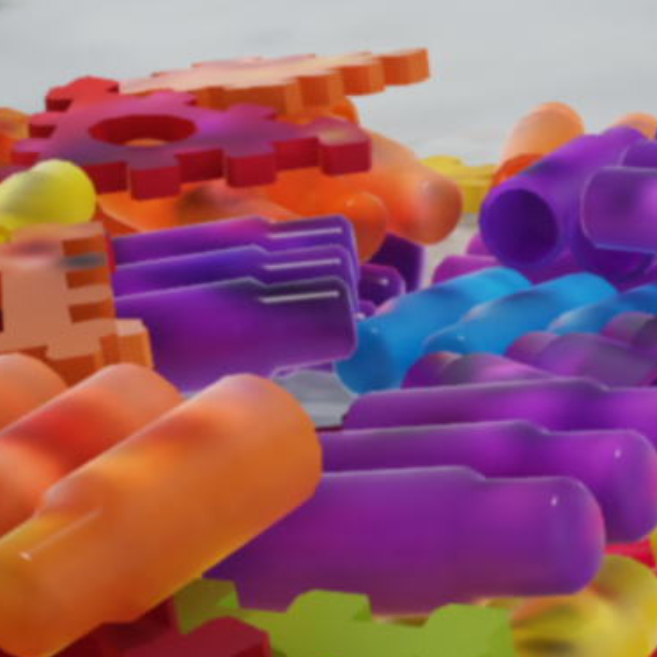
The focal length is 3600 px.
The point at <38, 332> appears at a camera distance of 40.5cm.
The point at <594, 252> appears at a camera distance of 56.1cm.
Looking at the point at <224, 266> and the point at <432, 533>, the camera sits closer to the point at <432, 533>.
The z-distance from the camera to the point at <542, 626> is 35.7cm.
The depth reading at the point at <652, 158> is 52.7cm.
